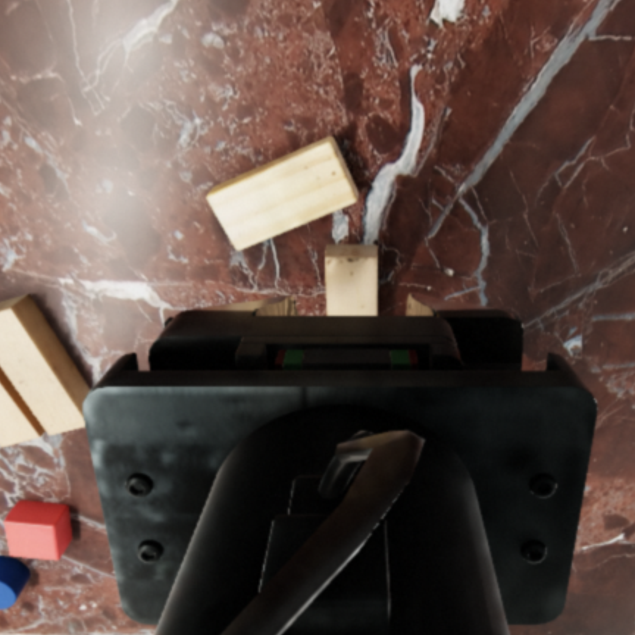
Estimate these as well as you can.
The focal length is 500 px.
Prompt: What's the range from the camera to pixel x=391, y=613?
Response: 6.8 cm

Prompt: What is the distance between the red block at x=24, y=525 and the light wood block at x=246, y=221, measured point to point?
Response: 23.9 cm

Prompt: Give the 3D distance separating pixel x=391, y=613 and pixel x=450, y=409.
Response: 4.2 cm

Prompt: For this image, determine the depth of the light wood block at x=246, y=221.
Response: 21.7 cm

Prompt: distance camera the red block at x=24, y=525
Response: 33.1 cm

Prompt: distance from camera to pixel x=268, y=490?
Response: 8.7 cm

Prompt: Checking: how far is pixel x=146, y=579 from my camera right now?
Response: 12.8 cm

